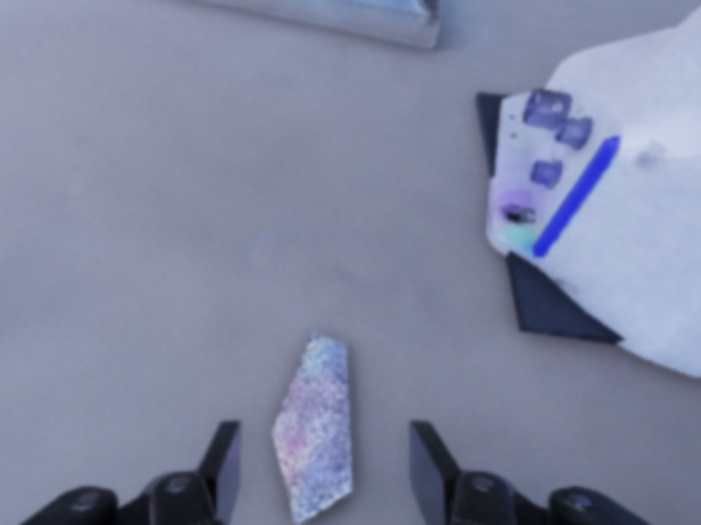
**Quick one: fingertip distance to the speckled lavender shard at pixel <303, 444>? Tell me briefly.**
approx 3.5 cm

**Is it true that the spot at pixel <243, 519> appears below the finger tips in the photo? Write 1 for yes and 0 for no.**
1.

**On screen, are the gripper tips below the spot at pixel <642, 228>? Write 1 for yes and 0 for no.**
1.

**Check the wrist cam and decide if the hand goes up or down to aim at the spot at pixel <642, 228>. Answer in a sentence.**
Go up to aim at the spot at pixel <642, 228>.

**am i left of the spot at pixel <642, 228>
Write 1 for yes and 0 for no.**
1

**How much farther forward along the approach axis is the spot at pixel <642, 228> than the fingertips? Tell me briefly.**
About 2.6 cm along the axis.

